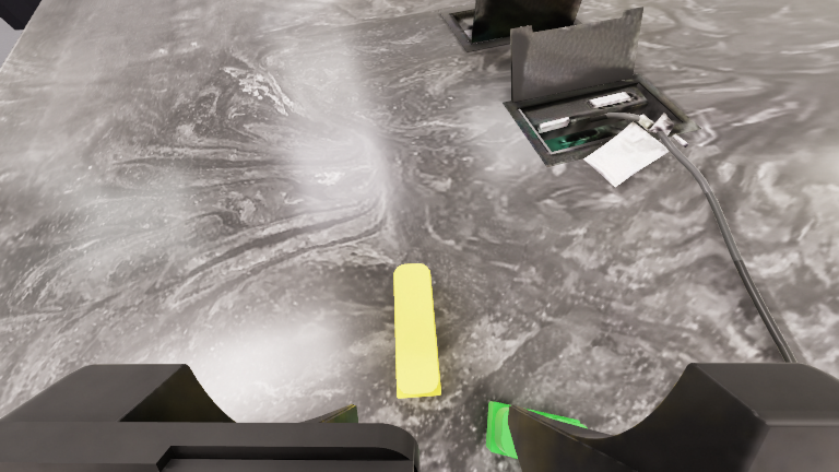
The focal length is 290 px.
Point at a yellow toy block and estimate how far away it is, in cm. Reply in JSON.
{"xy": [410, 301], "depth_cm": 21.5}
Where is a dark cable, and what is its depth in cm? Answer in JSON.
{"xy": [713, 202], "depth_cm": 30.0}
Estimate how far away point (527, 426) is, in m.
0.114
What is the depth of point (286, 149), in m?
0.368
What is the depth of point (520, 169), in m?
0.349
